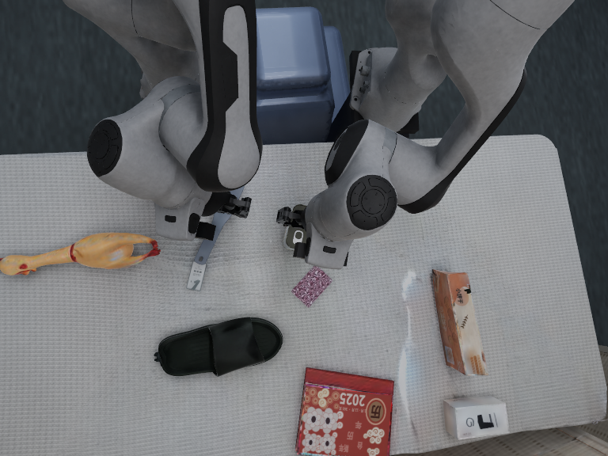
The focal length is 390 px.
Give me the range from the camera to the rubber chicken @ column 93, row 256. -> 31.4in
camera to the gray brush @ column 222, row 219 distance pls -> 34.7in
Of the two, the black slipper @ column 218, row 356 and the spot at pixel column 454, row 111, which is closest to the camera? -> The black slipper @ column 218, row 356
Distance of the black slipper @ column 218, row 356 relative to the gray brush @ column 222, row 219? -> 11.7in
